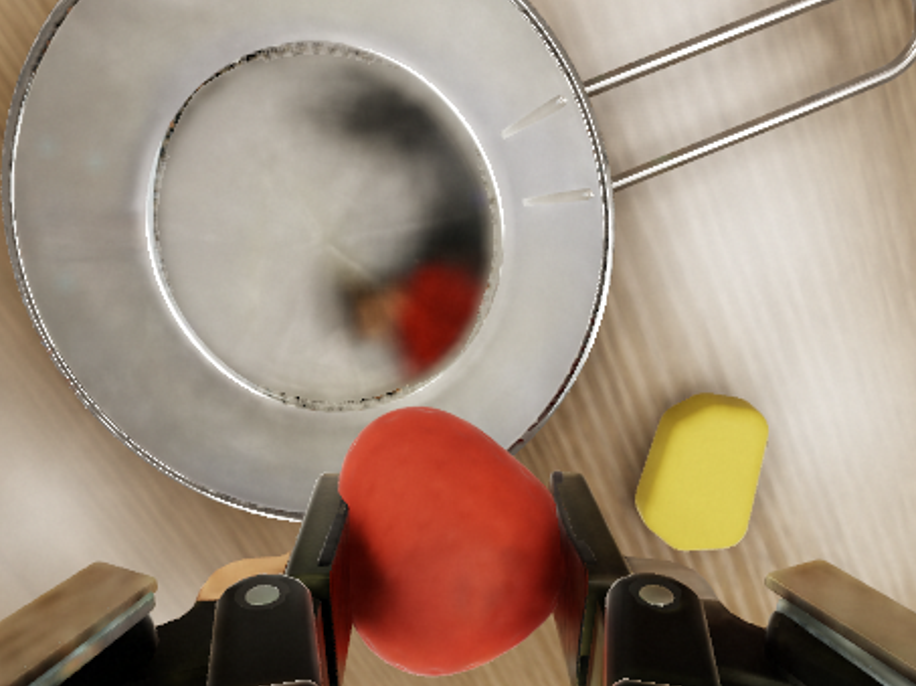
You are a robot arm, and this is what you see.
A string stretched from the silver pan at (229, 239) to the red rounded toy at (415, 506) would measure 0.11 m.
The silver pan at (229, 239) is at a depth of 0.18 m.
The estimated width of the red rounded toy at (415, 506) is 0.03 m.
